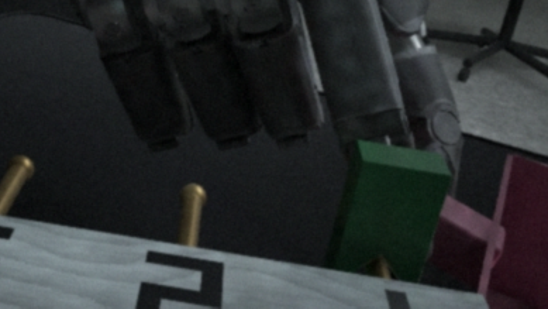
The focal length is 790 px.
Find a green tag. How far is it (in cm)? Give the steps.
Pixel: (395, 192)
Endpoints: (378, 256), (406, 148)
Span in the image = √((406 - 378)² + (256 - 148)²) = 112 px
Physical span ≈ 2.3 cm
Distance from the camera = focal length · physical span / span in the image = 790 · 2.3 / 112 = 16.2 cm
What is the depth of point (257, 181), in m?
0.363
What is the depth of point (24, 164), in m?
0.178
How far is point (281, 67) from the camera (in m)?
0.214
